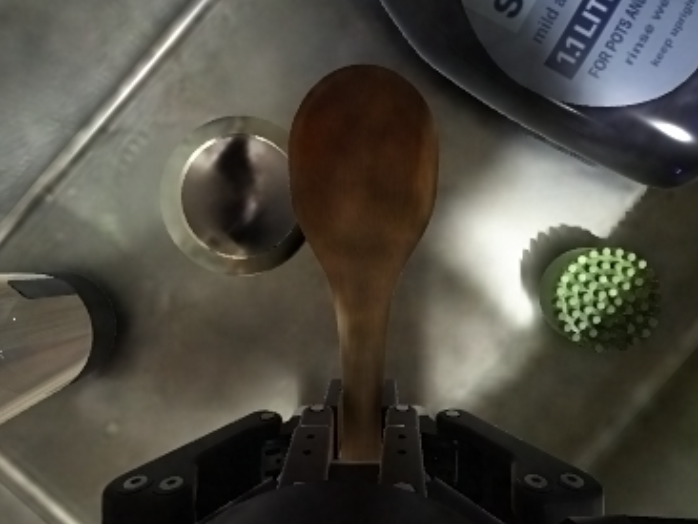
Query: What's the vertical misalignment between the gripper heading and the green scrub brush near (599, 282), seen in the wrist cam?
Result: I'd say 5.4 centimeters up.
Query: What's the sideways correction so the jaws line up with the green scrub brush near (599, 282)?
Result: Roughly 13.6 centimeters right.
